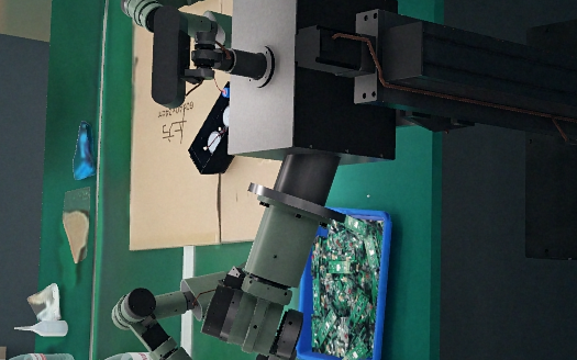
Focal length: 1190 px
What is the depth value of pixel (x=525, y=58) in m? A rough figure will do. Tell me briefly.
About 1.9 metres.
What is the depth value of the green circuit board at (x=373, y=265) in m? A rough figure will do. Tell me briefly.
About 2.5 metres.
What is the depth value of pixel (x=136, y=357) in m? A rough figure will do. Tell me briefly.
About 2.9 metres.
